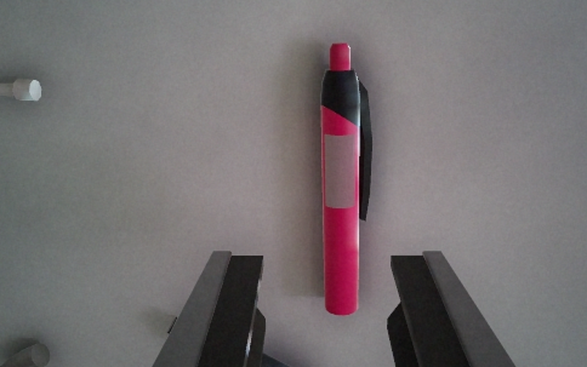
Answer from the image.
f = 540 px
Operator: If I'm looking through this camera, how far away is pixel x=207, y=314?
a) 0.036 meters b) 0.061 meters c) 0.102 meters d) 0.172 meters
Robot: c
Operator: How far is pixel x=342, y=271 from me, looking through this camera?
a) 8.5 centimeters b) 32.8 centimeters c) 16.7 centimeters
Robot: c
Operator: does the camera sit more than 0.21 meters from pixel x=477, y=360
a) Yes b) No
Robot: b
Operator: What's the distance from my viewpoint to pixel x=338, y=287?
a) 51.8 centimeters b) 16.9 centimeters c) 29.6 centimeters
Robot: b
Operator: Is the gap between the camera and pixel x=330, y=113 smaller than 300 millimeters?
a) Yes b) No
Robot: a
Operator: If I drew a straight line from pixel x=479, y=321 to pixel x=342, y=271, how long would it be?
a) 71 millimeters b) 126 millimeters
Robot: a
